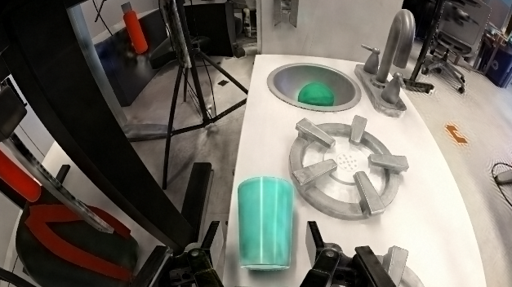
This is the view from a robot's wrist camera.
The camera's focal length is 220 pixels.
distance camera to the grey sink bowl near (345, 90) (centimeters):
37.1
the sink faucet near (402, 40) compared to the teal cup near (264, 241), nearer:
teal cup
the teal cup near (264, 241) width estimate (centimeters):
4.2
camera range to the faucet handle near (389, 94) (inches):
11.3
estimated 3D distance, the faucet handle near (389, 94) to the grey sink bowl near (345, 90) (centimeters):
10.3
